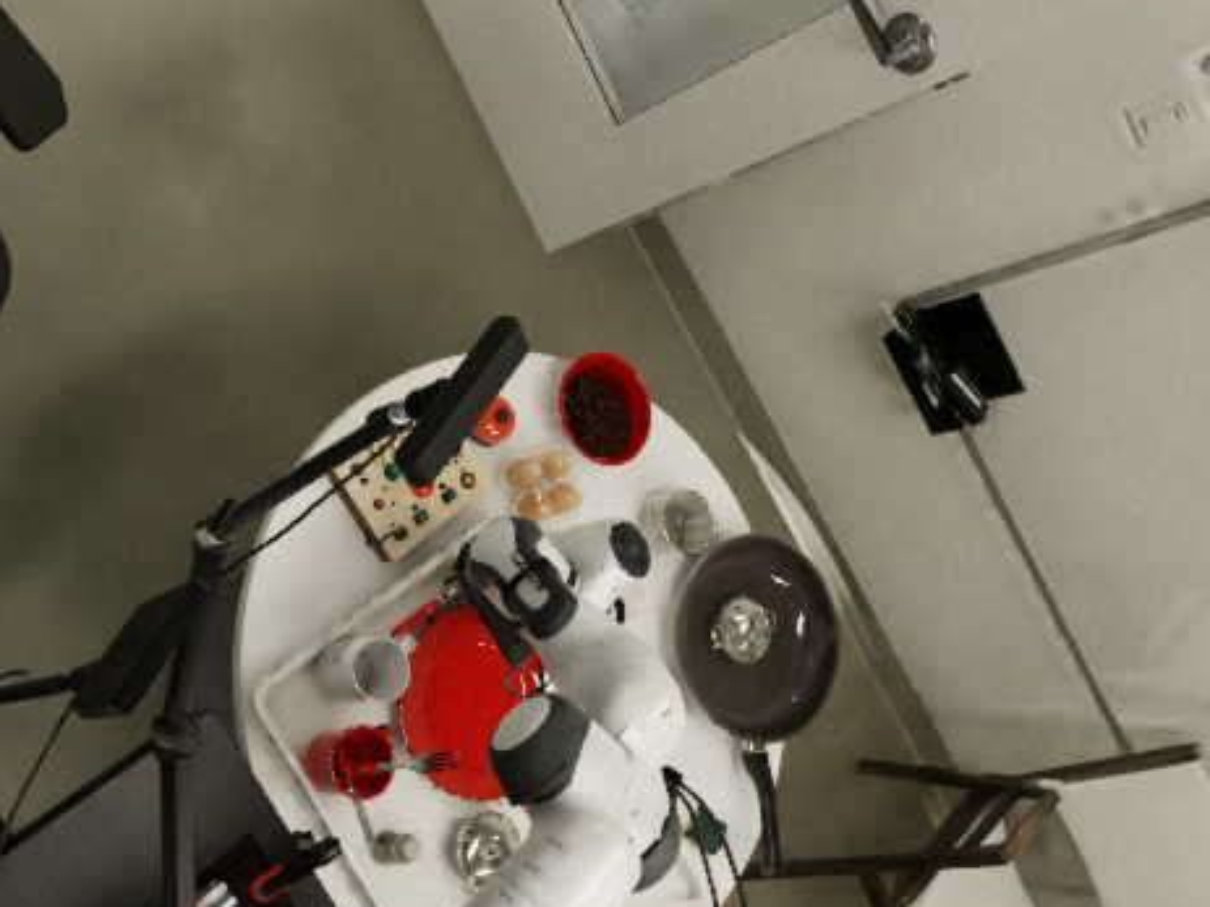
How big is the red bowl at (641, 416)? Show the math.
Real span ≈ 15.9 cm
Edge pixels: (602, 352), (602, 465)
Apparent span = 465 - 352 = 113 px
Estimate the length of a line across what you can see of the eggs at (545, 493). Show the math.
Real span ≈ 10.9 cm
Edge pixels: (530, 448), (555, 522)
Apparent span = √((555 - 530)² + (522 - 448)²) = 78 px
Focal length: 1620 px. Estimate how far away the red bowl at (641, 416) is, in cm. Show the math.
Distance from the camera = focal length × real span / apparent span = 1620 × 15.9 / 113 = 227.9 cm
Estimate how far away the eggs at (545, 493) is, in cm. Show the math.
Distance from the camera = focal length × real span / apparent span = 1620 × 10.9 / 78 = 226.4 cm
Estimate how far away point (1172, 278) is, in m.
2.586
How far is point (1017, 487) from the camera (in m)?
3.042
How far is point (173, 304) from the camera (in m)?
2.766
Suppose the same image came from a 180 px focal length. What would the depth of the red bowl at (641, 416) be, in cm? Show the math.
Distance from the camera = focal length × real span / apparent span = 180 × 15.9 / 113 = 25.3 cm
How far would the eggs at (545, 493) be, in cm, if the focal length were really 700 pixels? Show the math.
Distance from the camera = focal length × real span / apparent span = 700 × 10.9 / 78 = 97.8 cm
